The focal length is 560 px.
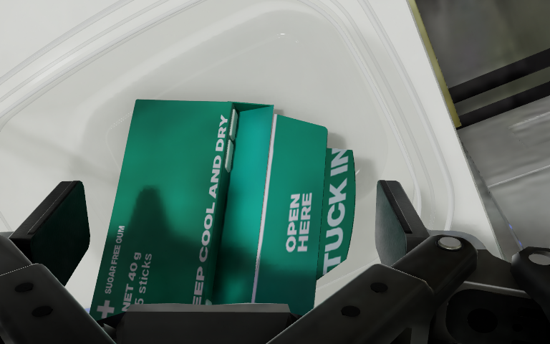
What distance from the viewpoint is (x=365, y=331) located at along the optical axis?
86mm

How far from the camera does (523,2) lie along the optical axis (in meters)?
1.02

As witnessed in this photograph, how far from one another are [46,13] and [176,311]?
0.551ft

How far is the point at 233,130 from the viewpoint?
213mm

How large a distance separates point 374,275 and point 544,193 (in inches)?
25.35

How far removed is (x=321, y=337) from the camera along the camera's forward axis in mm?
84

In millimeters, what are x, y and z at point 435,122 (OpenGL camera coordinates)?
(62, 19, -217)

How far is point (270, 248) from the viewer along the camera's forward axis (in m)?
0.19

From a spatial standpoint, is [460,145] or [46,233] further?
[460,145]

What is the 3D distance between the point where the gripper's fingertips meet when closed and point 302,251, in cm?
2.9

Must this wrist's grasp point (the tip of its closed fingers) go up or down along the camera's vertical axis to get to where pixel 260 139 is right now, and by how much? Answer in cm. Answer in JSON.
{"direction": "up", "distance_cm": 2.0}

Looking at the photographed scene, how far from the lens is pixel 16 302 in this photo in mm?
93

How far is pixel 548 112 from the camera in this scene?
2.932ft

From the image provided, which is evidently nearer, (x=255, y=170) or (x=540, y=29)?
(x=255, y=170)

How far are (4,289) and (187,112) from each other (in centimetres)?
12.7

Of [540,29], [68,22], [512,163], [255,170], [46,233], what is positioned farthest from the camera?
[540,29]

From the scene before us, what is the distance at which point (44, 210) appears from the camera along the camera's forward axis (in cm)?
14.0

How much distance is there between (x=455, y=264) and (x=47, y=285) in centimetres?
7.7

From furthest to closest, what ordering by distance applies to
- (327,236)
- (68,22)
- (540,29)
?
(540,29) → (68,22) → (327,236)

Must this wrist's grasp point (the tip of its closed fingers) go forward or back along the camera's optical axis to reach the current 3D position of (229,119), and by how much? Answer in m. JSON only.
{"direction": "forward", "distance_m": 0.033}

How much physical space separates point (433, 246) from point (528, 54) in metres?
1.06

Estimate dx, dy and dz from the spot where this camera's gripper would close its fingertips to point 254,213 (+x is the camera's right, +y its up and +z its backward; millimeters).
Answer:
(6, -8, -19)

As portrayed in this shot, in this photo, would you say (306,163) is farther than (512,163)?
No

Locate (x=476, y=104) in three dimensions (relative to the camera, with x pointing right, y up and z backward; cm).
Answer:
(39.9, 13.3, -110.0)

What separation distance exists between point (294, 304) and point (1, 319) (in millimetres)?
100

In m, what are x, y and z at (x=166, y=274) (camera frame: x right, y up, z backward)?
(-0.037, -0.035, -0.189)

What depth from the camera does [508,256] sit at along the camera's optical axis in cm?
61.7
